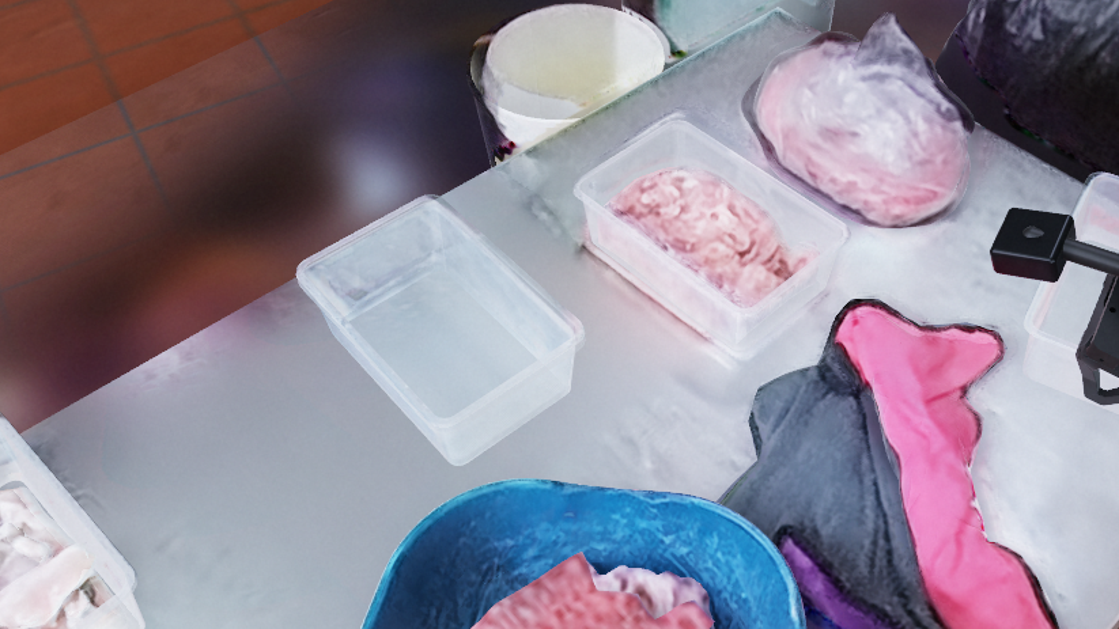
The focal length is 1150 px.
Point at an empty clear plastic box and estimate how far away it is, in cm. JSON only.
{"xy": [496, 325], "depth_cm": 87.1}
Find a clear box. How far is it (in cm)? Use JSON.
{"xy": [706, 311], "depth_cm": 85.4}
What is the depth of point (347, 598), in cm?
72.4
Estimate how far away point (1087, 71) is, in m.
1.321
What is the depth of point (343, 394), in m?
0.836
